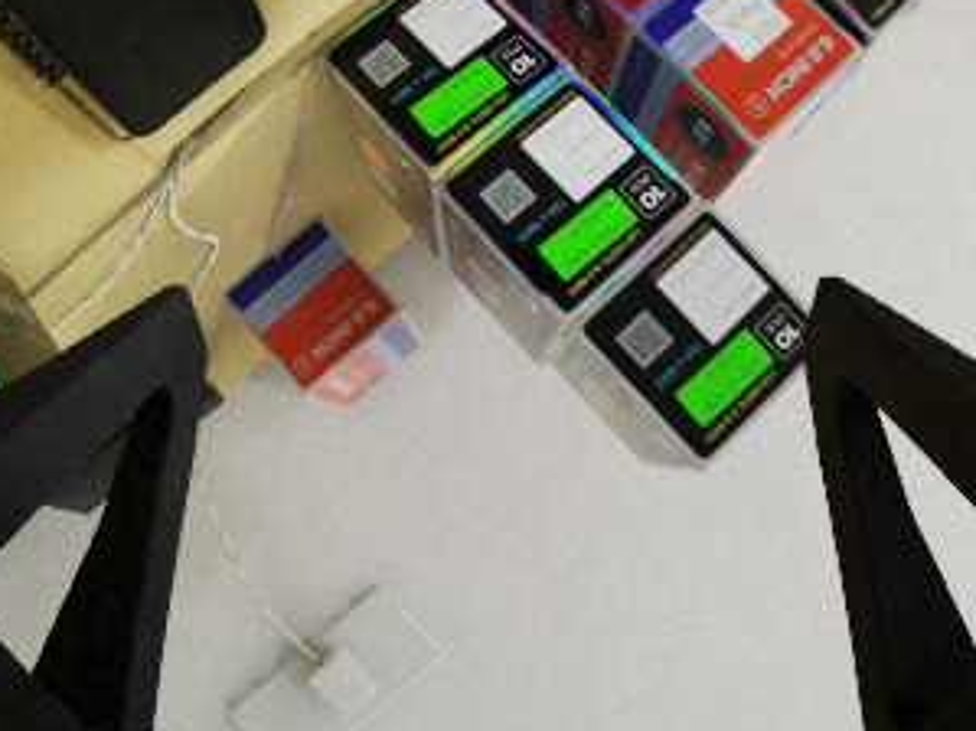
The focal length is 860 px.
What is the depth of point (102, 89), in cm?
29.9
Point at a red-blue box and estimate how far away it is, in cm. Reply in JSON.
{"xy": [742, 99], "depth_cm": 42.8}
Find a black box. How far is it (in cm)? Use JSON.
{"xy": [514, 256], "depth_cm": 40.7}
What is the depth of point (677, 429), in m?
0.391
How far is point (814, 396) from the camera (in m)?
0.116
